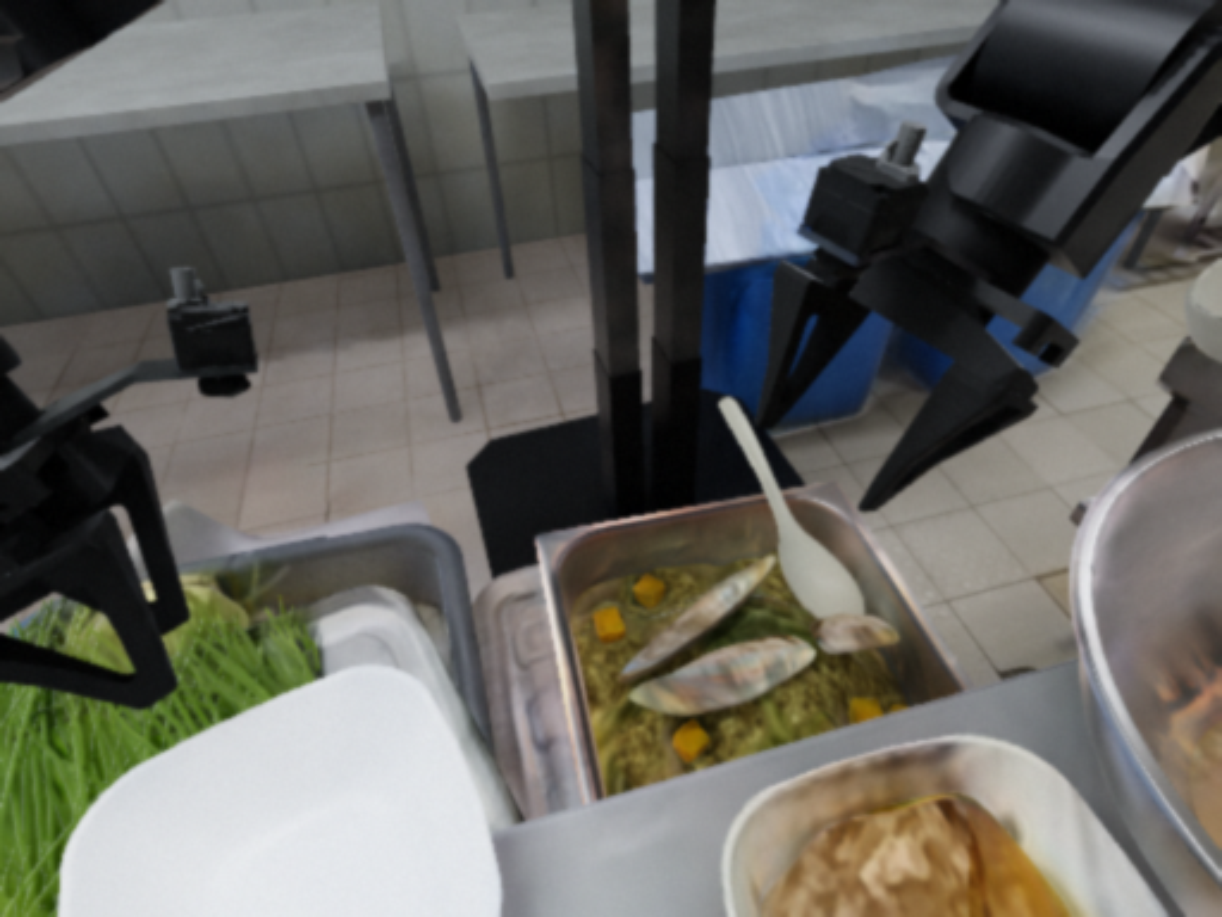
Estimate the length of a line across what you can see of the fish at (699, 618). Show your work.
True span ≈ 13.7 cm
Edge pixels: (624, 682), (774, 556)
Apparent span = √((774 − 624)² + (682 − 556)²) = 196 px
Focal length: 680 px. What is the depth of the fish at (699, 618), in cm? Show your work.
Depth = focal length × true span ÷ apparent span = 680 × 13.7 ÷ 196 = 47.5 cm
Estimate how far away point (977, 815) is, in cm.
28.0
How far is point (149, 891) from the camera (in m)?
0.279
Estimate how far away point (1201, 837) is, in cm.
19.3
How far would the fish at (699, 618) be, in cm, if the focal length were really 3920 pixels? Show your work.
Depth = focal length × true span ÷ apparent span = 3920 × 13.7 ÷ 196 = 274.0 cm
